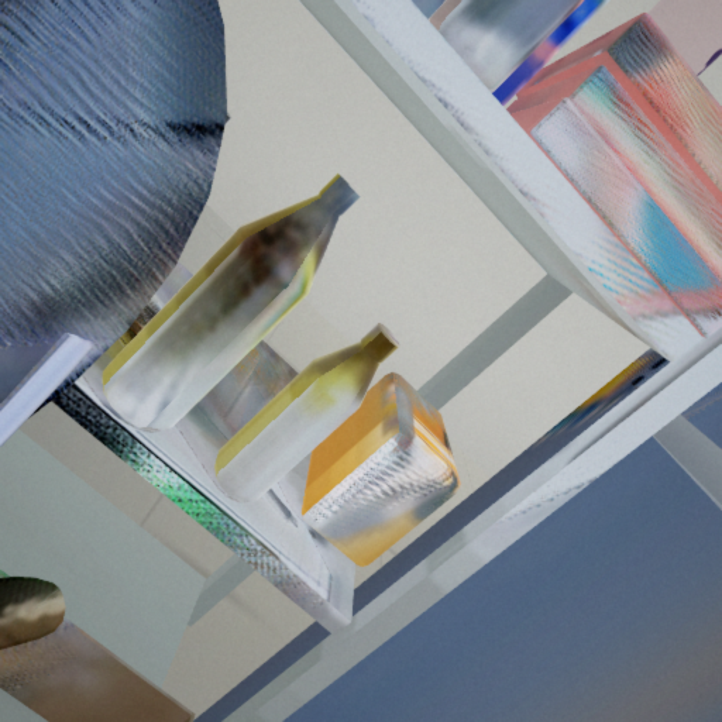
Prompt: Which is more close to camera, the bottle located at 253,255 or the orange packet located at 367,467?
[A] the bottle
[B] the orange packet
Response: [A]

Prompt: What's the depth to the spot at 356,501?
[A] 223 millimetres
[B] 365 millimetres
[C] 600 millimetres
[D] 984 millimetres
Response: [C]

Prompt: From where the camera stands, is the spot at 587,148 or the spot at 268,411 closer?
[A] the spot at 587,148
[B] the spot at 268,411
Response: [A]

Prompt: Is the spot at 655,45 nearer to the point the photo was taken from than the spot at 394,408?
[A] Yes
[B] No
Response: [A]

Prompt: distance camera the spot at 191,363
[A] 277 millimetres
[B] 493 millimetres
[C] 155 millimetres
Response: [B]

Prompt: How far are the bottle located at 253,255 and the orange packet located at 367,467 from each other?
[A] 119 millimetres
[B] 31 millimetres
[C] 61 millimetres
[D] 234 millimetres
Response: [D]

